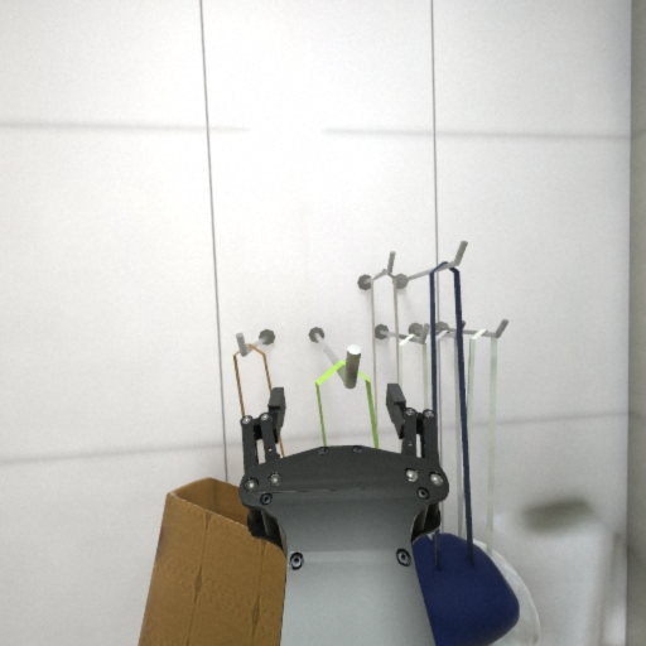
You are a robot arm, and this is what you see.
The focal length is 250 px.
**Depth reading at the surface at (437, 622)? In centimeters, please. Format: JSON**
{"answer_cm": 32.2}

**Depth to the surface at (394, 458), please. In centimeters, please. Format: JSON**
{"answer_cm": 12.0}

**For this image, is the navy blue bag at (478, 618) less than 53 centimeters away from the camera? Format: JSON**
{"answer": true}

